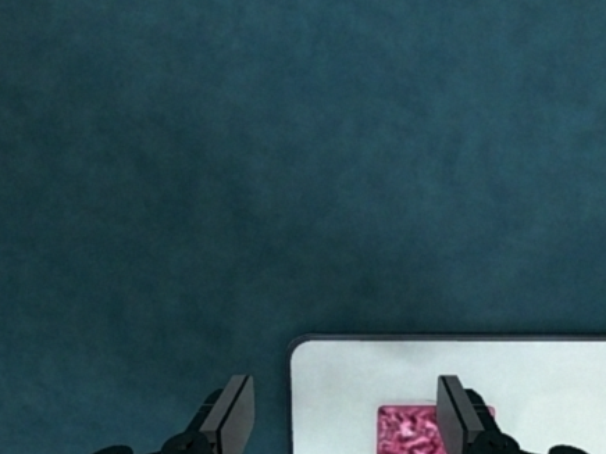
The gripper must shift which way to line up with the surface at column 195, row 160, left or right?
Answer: Hmm, left.
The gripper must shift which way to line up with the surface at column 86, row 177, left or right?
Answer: Hmm, left.
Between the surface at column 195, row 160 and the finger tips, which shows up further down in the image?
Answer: The finger tips are further down in the image.
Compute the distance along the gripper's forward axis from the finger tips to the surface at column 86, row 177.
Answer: About 3.8 cm along the axis.
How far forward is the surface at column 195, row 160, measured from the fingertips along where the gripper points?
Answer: 3.8 cm forward.
